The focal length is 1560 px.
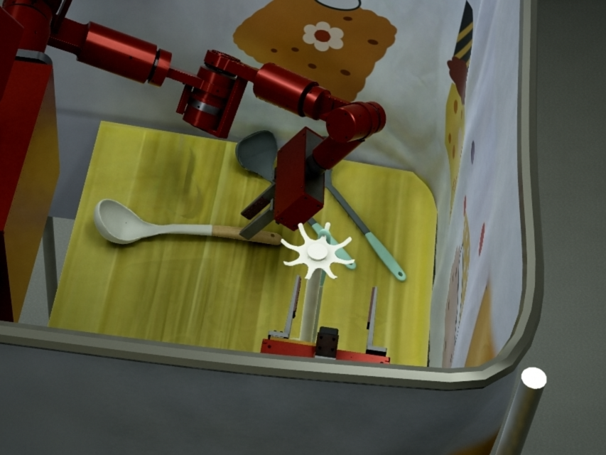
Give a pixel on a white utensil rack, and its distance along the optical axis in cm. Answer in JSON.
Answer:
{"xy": [314, 249], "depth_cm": 213.7}

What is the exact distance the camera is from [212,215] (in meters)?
2.701

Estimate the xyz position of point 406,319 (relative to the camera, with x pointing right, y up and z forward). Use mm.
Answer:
(172, -153, 2592)

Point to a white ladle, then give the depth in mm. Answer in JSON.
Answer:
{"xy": [125, 220], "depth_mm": 2668}

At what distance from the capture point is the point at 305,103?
242.1 cm

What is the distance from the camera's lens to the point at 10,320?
7.034 feet

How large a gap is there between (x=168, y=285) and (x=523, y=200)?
1.085m

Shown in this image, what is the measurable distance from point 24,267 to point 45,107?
224 millimetres

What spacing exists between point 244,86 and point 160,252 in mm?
333

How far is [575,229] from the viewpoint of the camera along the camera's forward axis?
3.724 metres

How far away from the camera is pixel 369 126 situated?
2.382 metres

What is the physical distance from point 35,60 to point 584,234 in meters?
1.845

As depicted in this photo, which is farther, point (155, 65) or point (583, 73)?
point (583, 73)

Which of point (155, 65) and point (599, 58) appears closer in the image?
point (155, 65)

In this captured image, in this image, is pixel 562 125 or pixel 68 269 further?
pixel 562 125

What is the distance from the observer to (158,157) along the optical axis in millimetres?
2777

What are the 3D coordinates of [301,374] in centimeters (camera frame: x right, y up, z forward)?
(-0.1, -13.7, 146.4)

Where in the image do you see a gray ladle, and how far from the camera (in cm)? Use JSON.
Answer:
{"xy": [256, 146], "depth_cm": 278.4}

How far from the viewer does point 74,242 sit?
264.1 cm

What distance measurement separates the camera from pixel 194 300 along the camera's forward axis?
2583 millimetres
